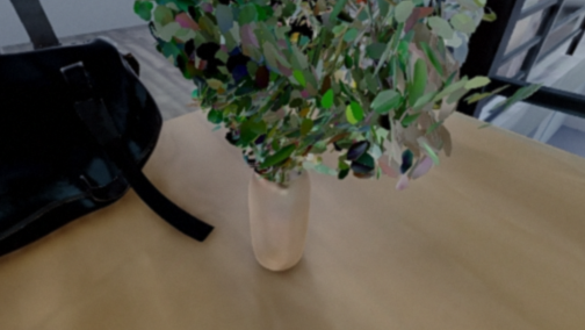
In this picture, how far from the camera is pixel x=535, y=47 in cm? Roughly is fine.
Its depth is about 155 cm.

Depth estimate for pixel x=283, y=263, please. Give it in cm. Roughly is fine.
Somewhere near 30 cm.

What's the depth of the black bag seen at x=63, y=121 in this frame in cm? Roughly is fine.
35 cm from the camera.

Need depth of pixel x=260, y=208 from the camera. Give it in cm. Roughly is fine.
25 cm, roughly.

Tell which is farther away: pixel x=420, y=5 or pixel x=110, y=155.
Pixel x=110, y=155, it's more distant.

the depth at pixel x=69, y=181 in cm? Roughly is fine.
35 cm from the camera.

